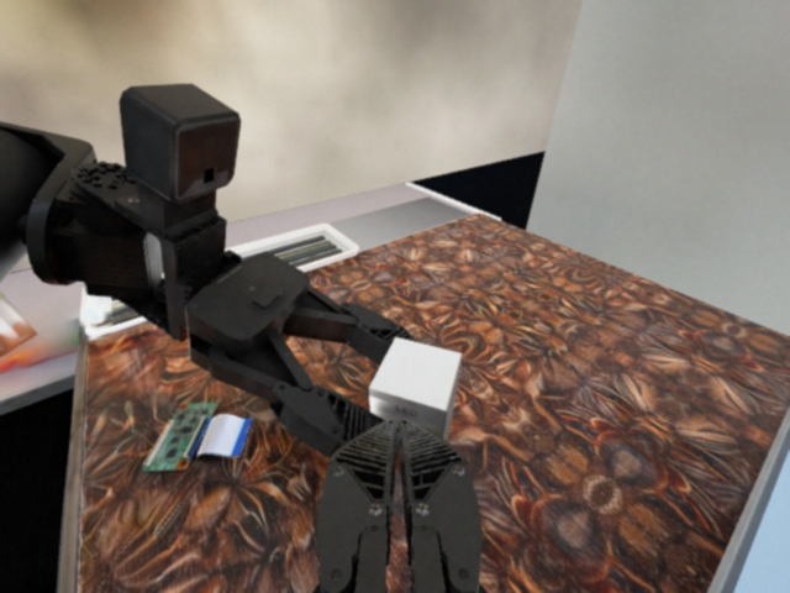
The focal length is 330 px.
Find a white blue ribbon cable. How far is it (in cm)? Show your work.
Pixel: (226, 431)
Edge pixels: (206, 432), (244, 444)
Size in the image = sqrt((244 - 206)^2 + (444 - 432)^2) = 40 px
Real size ≈ 3.3 cm
Distance = focal length * real size / size in the image = 330 * 3.3 / 40 = 27.2 cm
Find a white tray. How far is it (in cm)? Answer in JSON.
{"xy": [312, 231], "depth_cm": 58.2}
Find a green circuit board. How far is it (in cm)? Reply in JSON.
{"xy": [182, 439], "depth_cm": 26.5}
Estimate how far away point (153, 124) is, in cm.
14.7
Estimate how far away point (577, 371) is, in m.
0.33
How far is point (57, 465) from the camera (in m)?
0.53
